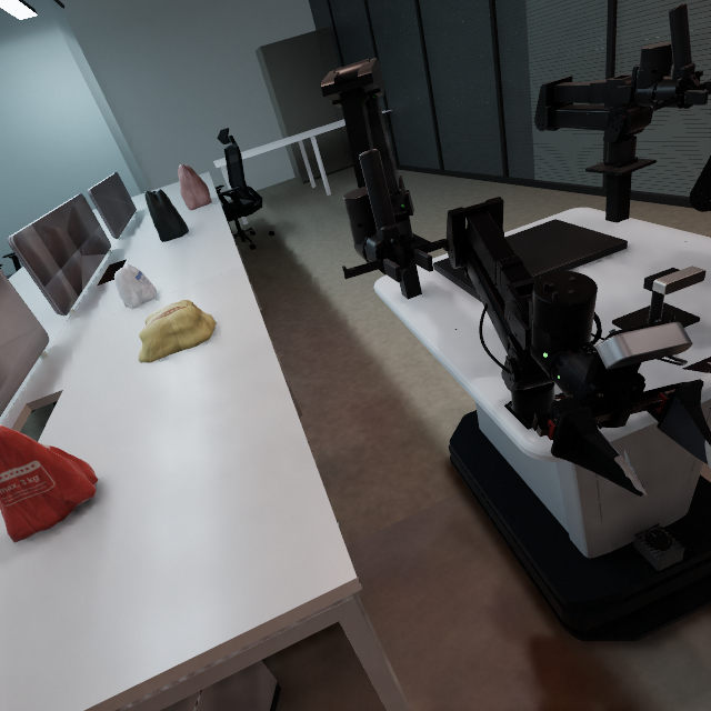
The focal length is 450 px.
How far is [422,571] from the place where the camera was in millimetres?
1295

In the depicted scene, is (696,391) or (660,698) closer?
(696,391)

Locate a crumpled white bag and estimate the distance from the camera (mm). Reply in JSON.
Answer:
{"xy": [130, 287], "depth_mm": 1590}

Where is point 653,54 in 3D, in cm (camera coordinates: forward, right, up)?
(92.4, 61.5, 61.9)

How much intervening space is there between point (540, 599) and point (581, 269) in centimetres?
83.4

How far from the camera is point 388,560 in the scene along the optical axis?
135.3 centimetres

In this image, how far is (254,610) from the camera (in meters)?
0.529

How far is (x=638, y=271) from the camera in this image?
0.954 meters

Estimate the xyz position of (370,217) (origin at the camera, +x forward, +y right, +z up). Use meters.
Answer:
(0.703, 0.024, 0.217)

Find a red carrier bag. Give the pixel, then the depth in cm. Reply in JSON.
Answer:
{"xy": [32, 486], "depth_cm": 71.2}

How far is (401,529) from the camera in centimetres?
143.0

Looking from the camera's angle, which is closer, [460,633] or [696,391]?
[696,391]

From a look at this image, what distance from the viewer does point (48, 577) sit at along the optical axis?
2.155ft

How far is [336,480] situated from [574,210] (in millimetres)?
1205

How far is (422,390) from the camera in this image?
6.539 feet

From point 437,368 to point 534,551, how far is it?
106.8 cm

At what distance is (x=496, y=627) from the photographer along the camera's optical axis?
1125mm

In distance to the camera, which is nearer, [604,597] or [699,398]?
[699,398]

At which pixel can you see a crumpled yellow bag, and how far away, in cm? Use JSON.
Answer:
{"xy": [188, 330], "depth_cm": 119.3}

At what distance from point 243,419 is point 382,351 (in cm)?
154.0
